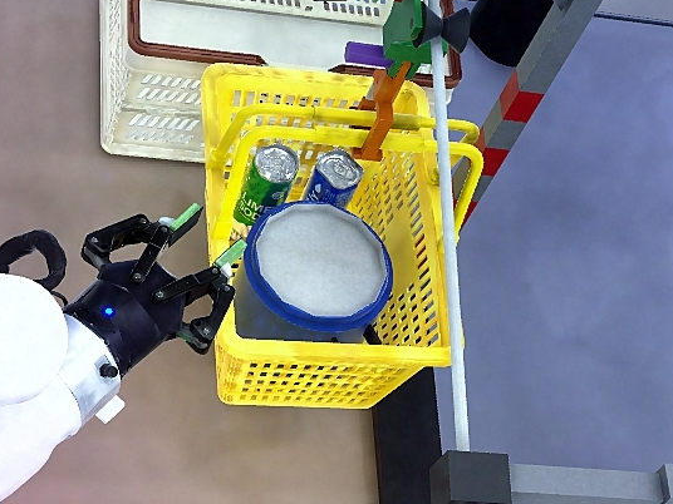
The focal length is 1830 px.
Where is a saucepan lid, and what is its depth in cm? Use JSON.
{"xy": [330, 285], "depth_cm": 190.6}
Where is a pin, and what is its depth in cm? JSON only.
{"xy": [353, 53], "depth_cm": 168.3}
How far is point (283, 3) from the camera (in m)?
2.317
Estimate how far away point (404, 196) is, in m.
2.001
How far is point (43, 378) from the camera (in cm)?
130.3
